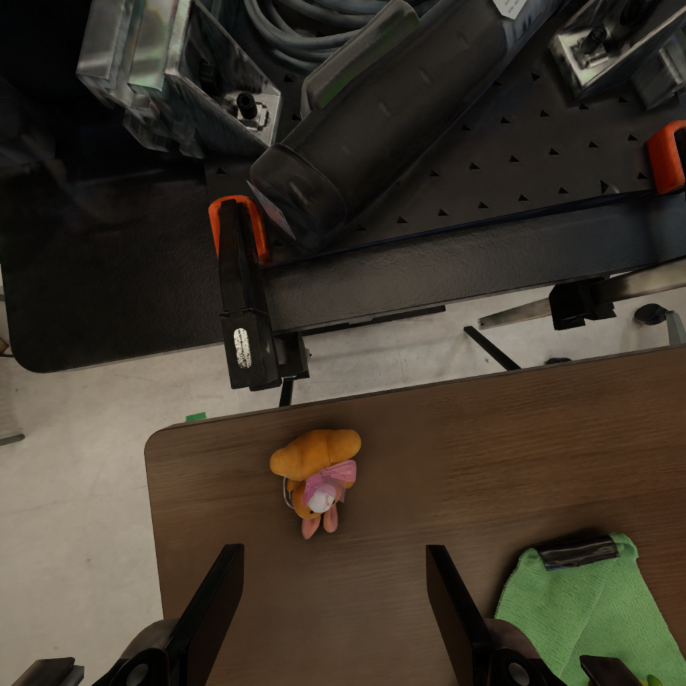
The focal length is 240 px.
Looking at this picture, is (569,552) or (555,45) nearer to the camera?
(555,45)

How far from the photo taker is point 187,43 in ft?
0.36

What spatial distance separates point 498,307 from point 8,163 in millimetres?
1110

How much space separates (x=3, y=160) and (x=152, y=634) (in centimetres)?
26.8

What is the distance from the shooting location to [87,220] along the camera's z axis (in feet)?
0.51

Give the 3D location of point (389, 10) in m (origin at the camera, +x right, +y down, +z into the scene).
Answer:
(0.019, -0.139, 0.101)

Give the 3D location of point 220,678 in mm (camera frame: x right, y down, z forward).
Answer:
(-91, 248, 178)

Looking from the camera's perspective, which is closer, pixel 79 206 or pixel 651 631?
pixel 79 206

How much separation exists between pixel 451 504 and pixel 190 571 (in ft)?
0.67

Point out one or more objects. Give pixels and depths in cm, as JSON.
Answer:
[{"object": "grey chair", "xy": [676, 333], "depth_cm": 79.3}, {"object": "black cylinder", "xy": [404, 75], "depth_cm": 9.9}]

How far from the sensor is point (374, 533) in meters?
0.18

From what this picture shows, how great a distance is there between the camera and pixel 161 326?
154mm

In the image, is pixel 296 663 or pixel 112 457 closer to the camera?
pixel 296 663

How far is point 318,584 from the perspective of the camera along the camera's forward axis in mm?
182

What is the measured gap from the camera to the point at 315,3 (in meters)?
0.15

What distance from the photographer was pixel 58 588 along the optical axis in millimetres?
852

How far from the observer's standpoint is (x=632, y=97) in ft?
0.50

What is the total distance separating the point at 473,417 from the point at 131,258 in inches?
10.48
